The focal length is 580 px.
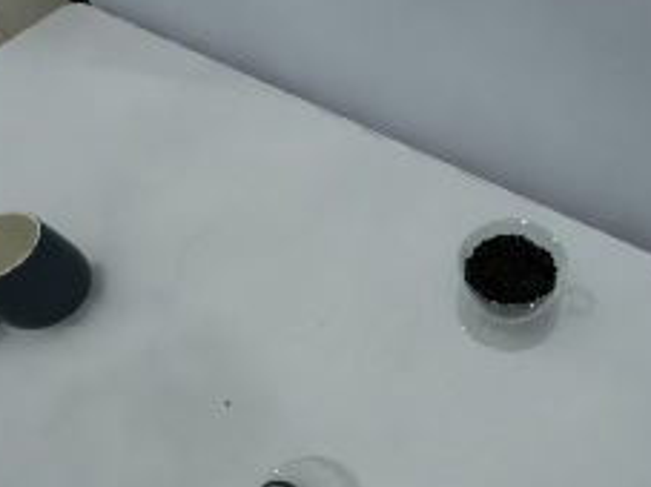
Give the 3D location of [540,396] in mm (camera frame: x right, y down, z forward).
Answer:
(184, 128, 451)

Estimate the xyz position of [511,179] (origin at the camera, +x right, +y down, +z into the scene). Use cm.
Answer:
(21.4, -7.0, 61.4)

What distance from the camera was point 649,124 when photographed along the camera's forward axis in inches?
17.55

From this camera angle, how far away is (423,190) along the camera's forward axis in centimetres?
61.7

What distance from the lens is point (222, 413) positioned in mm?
513

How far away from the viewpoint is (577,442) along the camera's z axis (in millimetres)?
422

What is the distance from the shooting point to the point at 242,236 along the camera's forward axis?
2.080 feet

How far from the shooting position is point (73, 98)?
0.853m

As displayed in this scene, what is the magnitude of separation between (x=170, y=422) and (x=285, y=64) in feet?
1.528

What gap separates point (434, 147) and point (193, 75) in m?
0.356

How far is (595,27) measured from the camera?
42.5 centimetres

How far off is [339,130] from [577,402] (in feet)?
1.361

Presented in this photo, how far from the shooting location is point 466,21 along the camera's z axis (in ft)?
1.682
